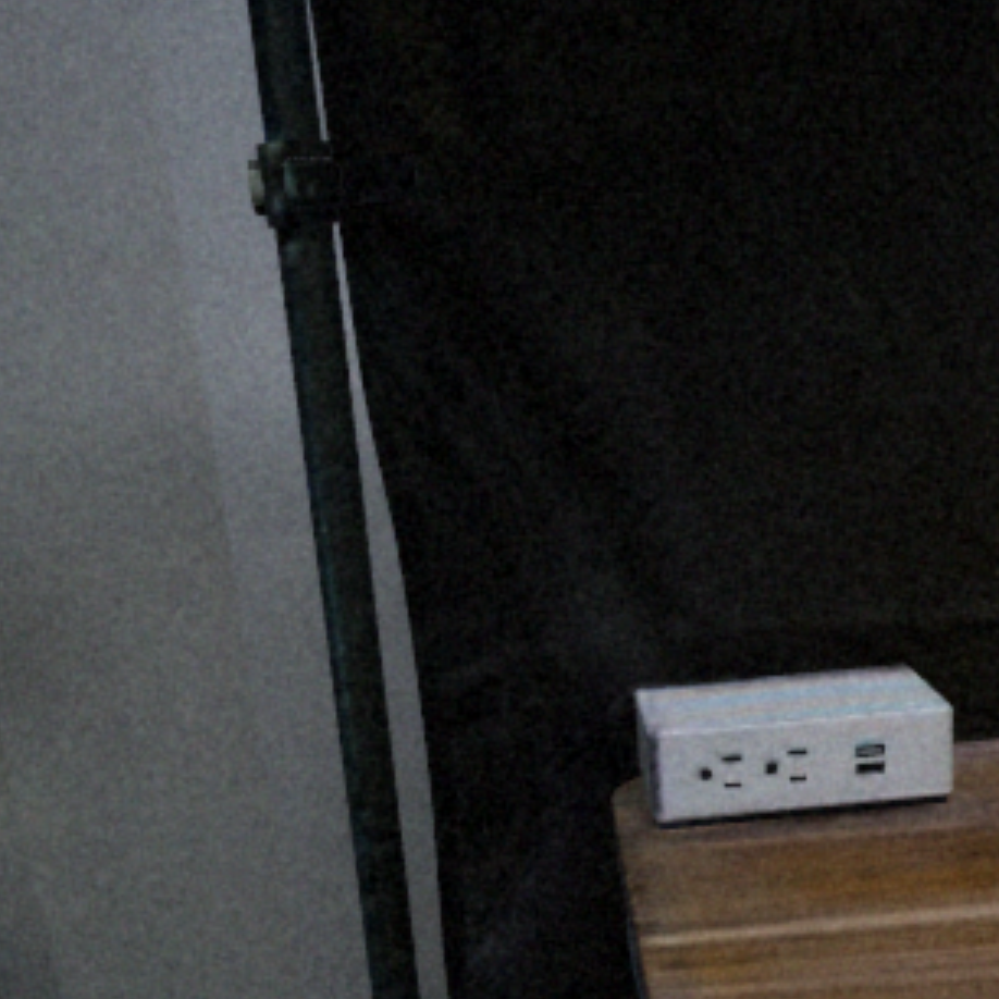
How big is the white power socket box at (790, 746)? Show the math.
True size ≈ 14.3 cm
Edges: (640, 760), (953, 731)
Size in the image = √((953 - 640)² + (760 - 731)²) = 314 px
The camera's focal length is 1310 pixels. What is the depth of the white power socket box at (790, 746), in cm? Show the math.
Depth = focal length · true size / size in the image = 1310 · 14.3 / 314 = 59.7 cm
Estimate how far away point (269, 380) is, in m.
1.26
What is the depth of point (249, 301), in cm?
123.3
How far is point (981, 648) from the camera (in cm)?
66.6
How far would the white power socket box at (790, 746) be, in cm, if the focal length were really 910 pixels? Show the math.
Depth = focal length · true size / size in the image = 910 · 14.3 / 314 = 41.4 cm
